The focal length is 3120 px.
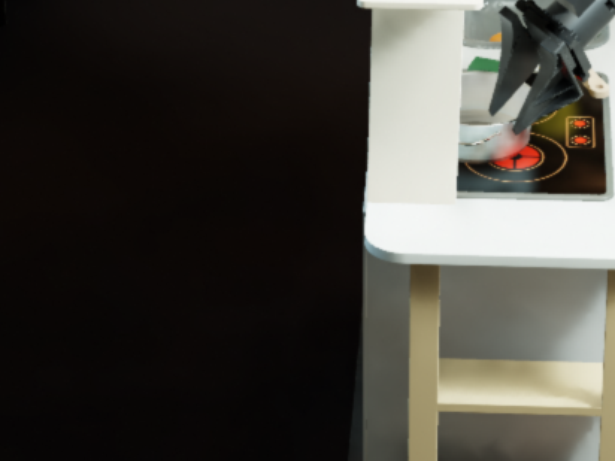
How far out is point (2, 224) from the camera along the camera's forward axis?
13.899 ft

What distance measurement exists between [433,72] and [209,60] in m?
1.565

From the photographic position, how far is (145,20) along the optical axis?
4760mm

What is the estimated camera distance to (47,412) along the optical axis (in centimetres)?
384.4

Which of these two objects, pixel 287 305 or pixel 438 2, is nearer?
pixel 438 2

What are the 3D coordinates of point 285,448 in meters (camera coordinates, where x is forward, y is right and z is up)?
(3.772, -0.026, -0.264)

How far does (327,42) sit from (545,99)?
152.6 cm

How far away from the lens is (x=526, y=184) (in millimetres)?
3210

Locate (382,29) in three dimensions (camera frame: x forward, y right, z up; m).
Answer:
(3.085, 0.075, 0.199)

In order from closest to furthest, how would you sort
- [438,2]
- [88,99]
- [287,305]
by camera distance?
[438,2] < [287,305] < [88,99]

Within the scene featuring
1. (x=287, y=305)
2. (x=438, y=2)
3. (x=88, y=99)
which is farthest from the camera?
(x=88, y=99)

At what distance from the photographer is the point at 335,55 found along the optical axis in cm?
465.3

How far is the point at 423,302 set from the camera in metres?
3.144

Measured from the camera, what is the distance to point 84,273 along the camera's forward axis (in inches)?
162.38

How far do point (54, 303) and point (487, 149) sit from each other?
99.5 centimetres

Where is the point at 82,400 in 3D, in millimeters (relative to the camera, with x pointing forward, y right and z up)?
(3866, -278, -211)

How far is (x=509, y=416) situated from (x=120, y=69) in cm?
146.7

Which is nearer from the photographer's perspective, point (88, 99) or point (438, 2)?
point (438, 2)

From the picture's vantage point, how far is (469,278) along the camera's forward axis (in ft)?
10.585

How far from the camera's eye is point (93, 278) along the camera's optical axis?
4.115 metres

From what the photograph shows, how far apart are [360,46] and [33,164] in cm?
58.2

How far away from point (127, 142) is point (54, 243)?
0.291 metres
